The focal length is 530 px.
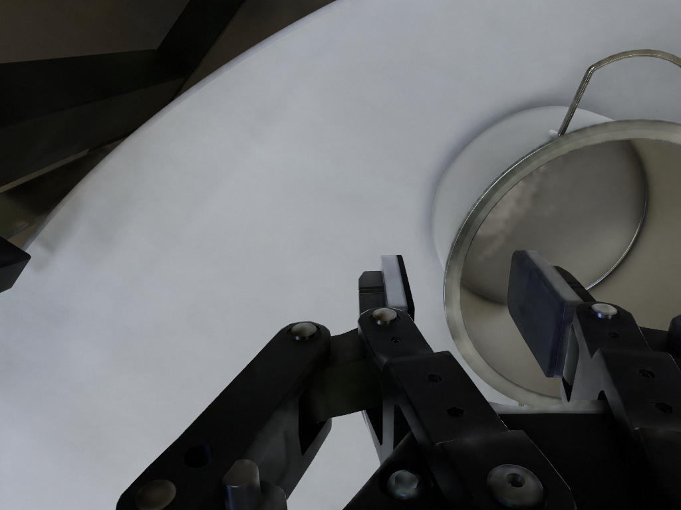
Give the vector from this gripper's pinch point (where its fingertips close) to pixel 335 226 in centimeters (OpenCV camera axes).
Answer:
(-3.8, -2.0, 6.2)

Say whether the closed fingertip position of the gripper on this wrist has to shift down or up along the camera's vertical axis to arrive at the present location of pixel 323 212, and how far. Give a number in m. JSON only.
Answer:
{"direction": "up", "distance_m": 0.026}

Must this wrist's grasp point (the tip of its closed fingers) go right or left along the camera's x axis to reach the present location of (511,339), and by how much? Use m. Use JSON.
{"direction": "right", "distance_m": 0.032}

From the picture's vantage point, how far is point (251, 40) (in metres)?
0.879

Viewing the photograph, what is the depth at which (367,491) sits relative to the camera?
7.8cm

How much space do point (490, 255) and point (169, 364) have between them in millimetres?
161

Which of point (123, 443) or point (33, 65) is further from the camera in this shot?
point (33, 65)

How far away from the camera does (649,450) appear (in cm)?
7.2

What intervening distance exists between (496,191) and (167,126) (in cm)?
13.4

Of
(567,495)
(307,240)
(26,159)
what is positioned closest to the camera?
(567,495)

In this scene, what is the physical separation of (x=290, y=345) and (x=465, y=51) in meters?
0.143

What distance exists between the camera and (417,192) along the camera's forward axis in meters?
0.222

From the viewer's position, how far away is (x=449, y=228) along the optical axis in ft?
0.608

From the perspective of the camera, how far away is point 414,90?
20.6 cm

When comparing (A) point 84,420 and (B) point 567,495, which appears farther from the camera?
(A) point 84,420

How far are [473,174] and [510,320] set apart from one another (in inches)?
3.02

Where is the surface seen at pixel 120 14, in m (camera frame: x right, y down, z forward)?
(-0.360, -0.394, 0.867)

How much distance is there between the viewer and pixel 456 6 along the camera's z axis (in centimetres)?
19.4

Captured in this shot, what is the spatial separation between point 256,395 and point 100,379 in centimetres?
20.0

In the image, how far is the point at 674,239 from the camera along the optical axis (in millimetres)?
202

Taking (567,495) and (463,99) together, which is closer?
(567,495)

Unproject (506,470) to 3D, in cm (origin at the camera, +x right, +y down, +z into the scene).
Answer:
(2.1, 2.7, 6.7)

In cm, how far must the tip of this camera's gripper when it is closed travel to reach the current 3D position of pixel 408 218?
6.5

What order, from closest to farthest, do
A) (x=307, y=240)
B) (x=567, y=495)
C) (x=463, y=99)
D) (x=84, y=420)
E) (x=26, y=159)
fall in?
1. (x=567, y=495)
2. (x=463, y=99)
3. (x=307, y=240)
4. (x=84, y=420)
5. (x=26, y=159)

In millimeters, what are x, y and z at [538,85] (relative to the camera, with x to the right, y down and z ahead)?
(76, -65, 204)

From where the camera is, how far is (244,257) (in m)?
0.236

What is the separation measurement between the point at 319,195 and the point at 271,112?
1.53 inches
